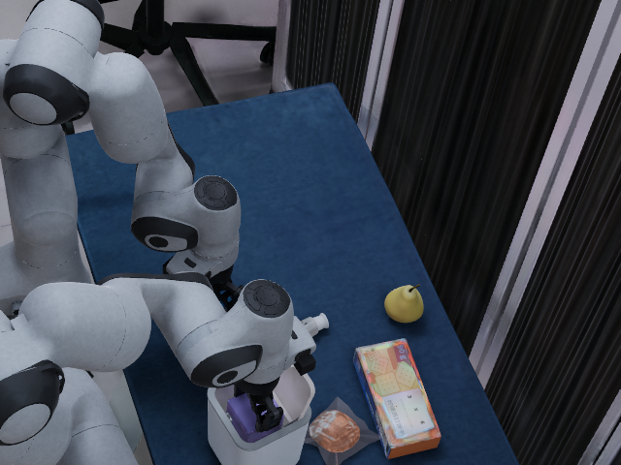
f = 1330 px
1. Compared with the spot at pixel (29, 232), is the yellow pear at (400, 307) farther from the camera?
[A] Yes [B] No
[A] Yes
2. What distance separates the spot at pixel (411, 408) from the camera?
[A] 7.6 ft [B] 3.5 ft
[A] 7.6 ft
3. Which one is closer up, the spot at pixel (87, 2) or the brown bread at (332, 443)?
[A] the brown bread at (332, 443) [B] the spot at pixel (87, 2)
[B] the spot at pixel (87, 2)
